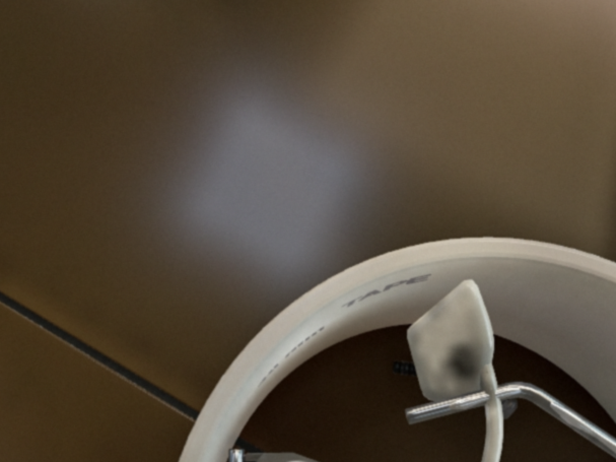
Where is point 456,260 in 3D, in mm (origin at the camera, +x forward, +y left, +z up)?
(115, -20, -4)

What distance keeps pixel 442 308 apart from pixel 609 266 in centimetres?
4.3

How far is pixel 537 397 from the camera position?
8.0 cm

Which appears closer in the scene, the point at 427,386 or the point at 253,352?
the point at 427,386

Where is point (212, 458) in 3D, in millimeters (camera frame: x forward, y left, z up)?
(119, 13, -32)

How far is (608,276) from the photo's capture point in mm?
114

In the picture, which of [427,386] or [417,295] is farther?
[417,295]

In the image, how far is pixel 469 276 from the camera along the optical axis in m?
0.12

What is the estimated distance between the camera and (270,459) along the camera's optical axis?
7.1 centimetres

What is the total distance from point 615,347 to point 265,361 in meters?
0.06

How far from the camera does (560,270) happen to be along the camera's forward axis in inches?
4.56

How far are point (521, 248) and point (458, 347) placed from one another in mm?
38

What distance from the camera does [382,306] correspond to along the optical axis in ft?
0.45

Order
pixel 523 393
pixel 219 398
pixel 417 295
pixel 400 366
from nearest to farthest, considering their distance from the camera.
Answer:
pixel 523 393
pixel 219 398
pixel 417 295
pixel 400 366

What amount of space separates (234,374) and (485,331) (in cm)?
4.1

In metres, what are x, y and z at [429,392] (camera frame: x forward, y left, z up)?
(0.082, -0.012, -0.016)

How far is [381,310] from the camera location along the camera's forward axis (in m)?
0.14

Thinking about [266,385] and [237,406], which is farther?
[266,385]

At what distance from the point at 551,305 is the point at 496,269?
0.02 metres

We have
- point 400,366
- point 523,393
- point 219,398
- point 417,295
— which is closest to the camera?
point 523,393

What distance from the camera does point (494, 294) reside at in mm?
135

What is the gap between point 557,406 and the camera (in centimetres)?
7.9

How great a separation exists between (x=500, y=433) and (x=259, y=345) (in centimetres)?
4.0
